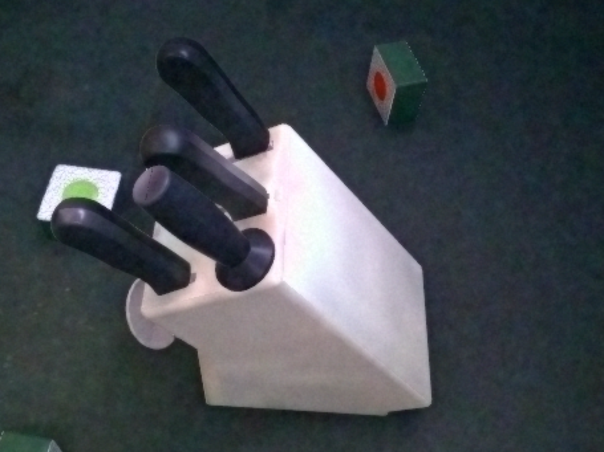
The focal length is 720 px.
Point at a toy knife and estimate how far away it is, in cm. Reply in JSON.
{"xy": [179, 68], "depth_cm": 24.4}
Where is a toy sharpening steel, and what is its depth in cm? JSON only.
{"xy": [193, 215], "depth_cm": 21.9}
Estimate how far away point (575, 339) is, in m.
0.388
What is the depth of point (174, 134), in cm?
22.3
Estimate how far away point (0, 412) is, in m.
0.342
